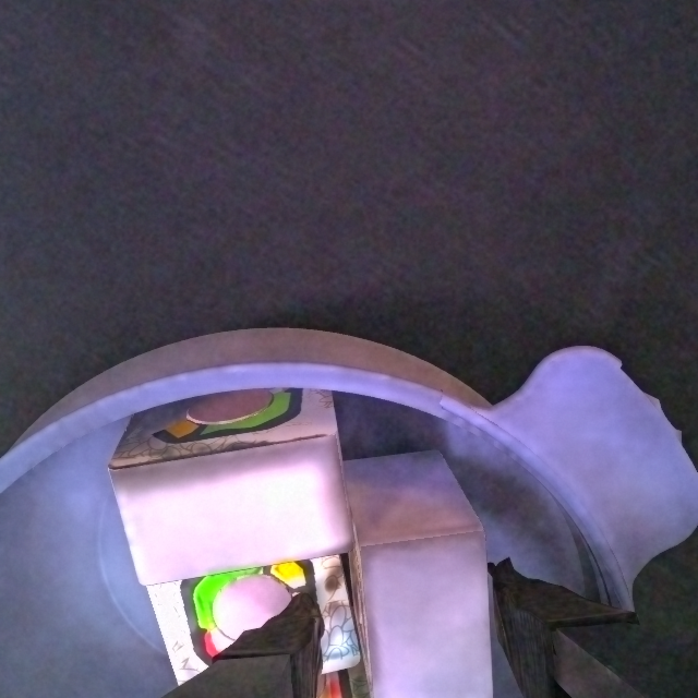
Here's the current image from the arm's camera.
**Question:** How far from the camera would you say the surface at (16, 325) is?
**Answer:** ~15.1 cm

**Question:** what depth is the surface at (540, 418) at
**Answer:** ~11.2 cm

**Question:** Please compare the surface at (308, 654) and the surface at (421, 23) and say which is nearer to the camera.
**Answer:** The surface at (308, 654)

